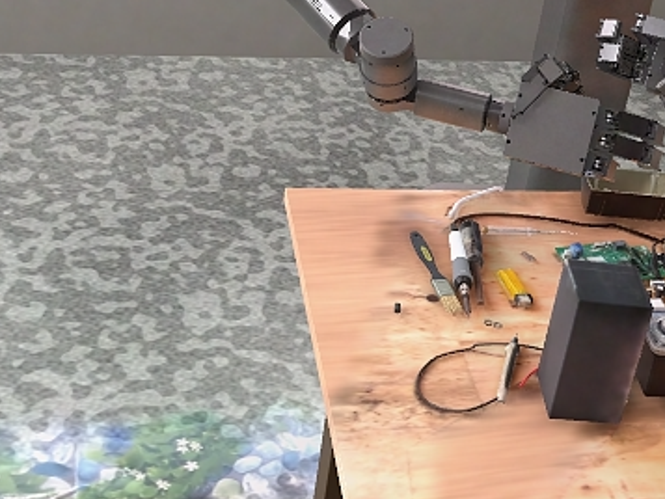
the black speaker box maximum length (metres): 0.17
